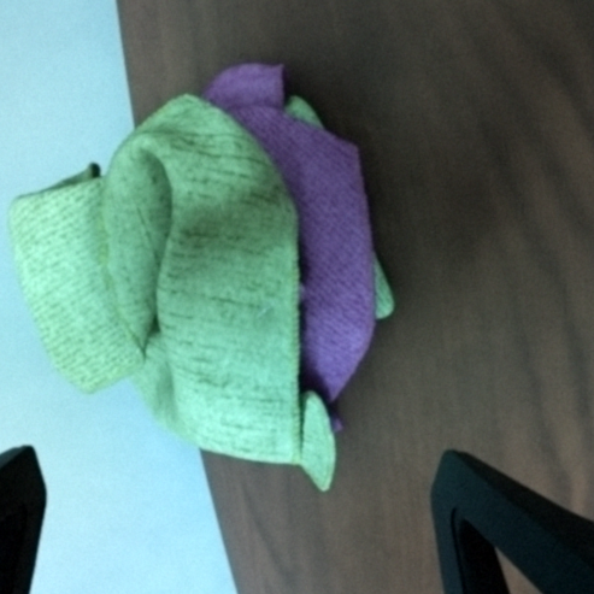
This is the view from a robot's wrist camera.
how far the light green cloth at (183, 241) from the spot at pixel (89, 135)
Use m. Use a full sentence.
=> The light green cloth at (183, 241) and the spot at pixel (89, 135) are 0.263 m apart.
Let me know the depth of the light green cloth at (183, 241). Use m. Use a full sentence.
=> The estimated depth of the light green cloth at (183, 241) from the camera is 0.161 m.
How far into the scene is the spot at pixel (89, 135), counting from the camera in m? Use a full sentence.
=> The distance between the lens and the spot at pixel (89, 135) is 0.356 m.
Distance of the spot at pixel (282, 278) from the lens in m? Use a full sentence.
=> The spot at pixel (282, 278) has a depth from the camera of 0.192 m.
